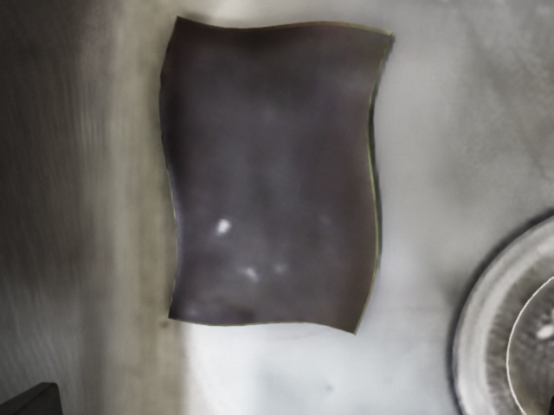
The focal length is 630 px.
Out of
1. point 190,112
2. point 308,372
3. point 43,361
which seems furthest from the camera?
point 308,372

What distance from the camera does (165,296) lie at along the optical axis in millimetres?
230

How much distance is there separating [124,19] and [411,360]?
157 mm

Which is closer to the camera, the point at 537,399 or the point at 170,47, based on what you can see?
the point at 170,47

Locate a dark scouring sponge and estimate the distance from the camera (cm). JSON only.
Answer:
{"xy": [235, 98], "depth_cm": 20.9}

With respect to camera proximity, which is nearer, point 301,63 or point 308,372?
point 301,63

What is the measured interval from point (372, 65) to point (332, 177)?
0.127 feet

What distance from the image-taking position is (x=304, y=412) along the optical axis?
0.785ft

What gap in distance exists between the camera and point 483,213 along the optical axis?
222 millimetres

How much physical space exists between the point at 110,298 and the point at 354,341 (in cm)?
9.0

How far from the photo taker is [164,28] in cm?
21.0

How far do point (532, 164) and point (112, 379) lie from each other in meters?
0.166

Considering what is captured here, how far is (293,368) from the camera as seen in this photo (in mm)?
236

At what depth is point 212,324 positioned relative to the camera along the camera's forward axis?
226mm

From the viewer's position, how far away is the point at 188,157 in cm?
21.4

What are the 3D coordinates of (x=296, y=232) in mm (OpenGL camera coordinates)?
(7, -8, -216)

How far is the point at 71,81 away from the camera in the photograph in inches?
7.63

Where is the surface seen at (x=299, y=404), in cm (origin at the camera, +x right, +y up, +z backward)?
(0.9, -7.5, -23.9)
